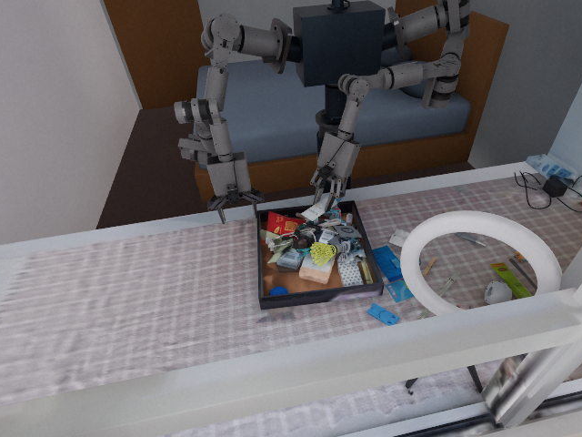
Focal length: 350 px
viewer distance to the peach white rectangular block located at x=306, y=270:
956 mm
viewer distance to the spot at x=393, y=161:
2530 mm
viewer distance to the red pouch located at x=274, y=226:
1077 mm
